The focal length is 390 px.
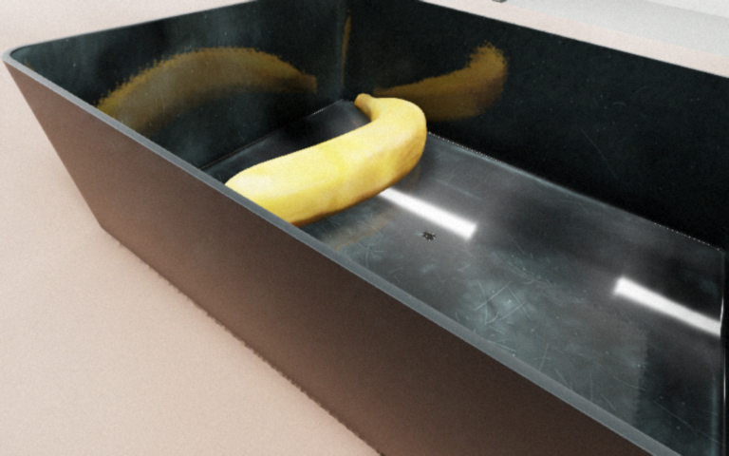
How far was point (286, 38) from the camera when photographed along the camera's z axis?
0.921 feet

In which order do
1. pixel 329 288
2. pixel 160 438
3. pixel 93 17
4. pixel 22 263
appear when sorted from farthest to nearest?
1. pixel 93 17
2. pixel 22 263
3. pixel 160 438
4. pixel 329 288

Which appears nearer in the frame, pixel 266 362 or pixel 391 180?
pixel 266 362

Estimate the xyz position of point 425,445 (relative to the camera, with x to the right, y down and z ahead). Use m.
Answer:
(0.018, 0.065, 0.118)

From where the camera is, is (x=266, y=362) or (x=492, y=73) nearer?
(x=266, y=362)

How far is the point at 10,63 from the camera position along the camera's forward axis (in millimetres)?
153

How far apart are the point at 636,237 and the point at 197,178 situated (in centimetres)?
26.3

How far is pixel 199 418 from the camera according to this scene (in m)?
0.155

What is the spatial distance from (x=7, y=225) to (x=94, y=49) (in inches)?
4.58

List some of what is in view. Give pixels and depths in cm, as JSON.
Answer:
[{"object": "yellow banana", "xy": [353, 176], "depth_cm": 22.8}]

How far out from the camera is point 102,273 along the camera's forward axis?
20.3 centimetres

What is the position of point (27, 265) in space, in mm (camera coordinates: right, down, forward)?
(-174, 19, 203)

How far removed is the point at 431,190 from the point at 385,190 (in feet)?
0.105

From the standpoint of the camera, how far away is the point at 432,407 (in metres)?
0.101

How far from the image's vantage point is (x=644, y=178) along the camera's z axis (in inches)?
10.05

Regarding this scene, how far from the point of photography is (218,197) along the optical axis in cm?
10.7

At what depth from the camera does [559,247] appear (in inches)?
9.38

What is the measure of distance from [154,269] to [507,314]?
0.594 ft
